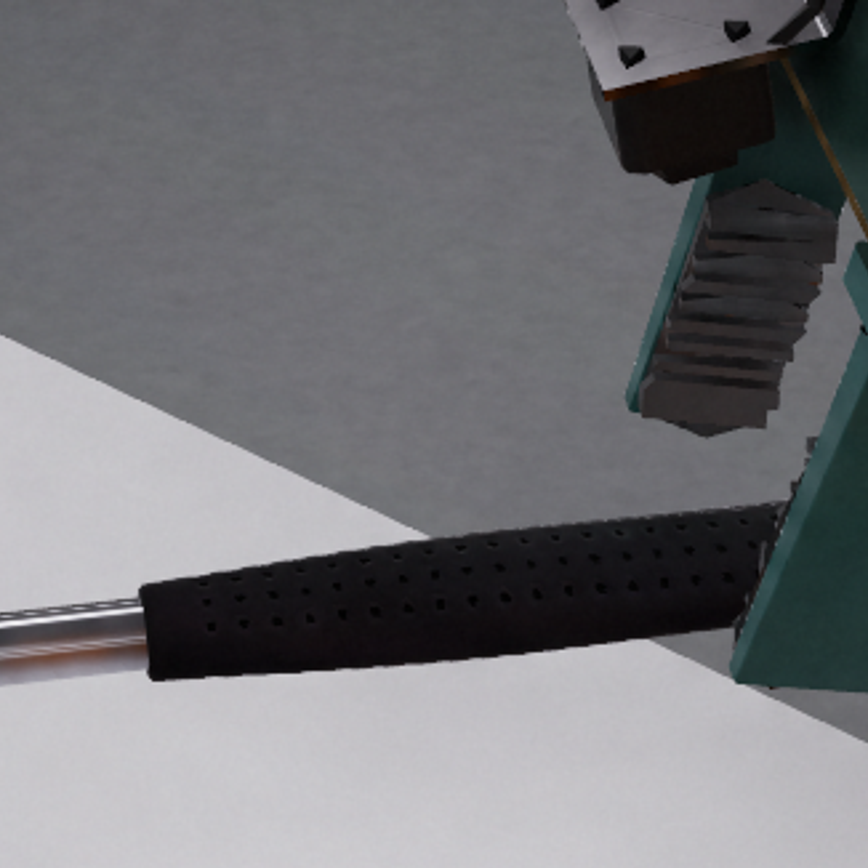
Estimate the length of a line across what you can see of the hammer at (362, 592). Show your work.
Physical span ≈ 2.1 cm
Edge pixels: (358, 548), (371, 667)
Span in the image = √((371 - 358)² + (667 - 548)²) = 120 px
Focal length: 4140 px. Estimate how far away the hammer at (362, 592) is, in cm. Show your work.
Distance from the camera = focal length · physical span / span in the image = 4140 · 2.1 / 120 = 72.5 cm
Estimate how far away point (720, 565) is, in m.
0.716
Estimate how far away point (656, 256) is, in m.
2.606
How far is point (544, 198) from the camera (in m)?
2.668
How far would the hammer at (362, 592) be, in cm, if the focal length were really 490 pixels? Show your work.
Distance from the camera = focal length · physical span / span in the image = 490 · 2.1 / 120 = 8.6 cm
